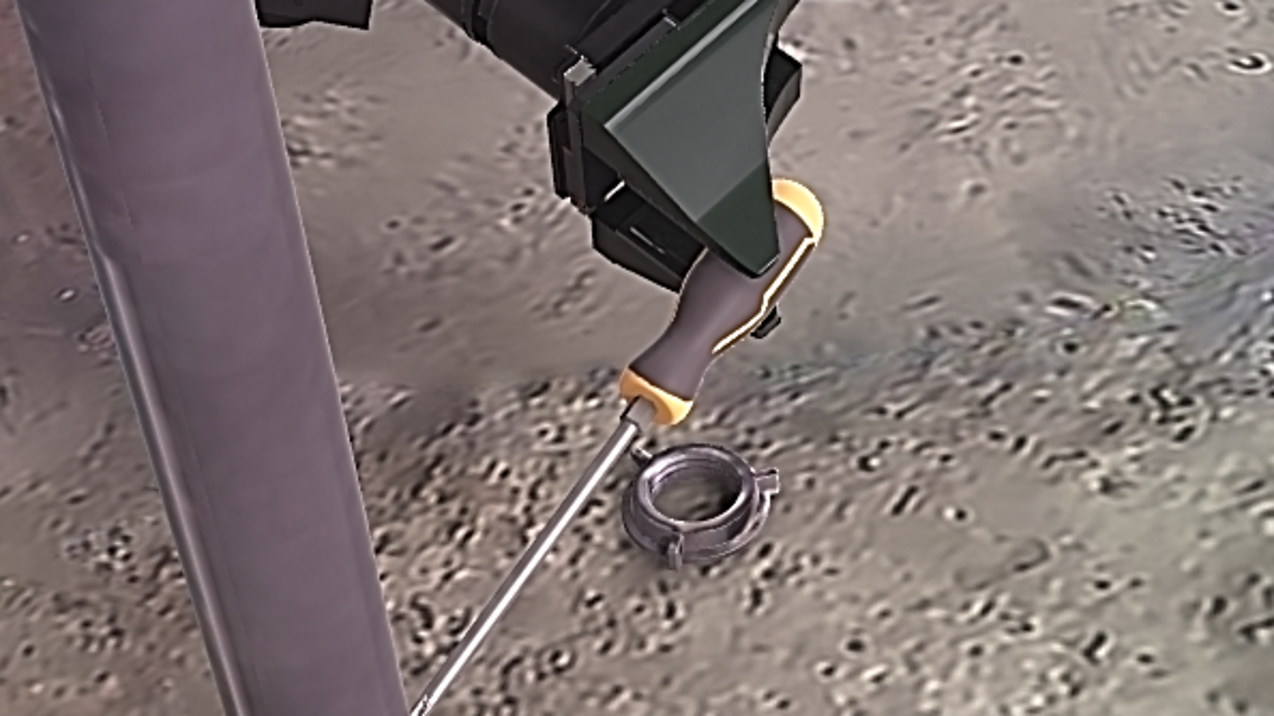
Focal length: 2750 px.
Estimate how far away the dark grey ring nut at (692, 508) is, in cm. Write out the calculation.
Real size ≈ 5.5 cm
Edges: (621, 508), (769, 508)
Apparent size = 769 - 621 = 148 px
Depth = focal length * real size / apparent size = 2750 * 5.5 / 148 = 102.2 cm
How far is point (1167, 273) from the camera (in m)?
1.096
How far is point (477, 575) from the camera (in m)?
1.003
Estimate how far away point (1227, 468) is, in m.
1.019
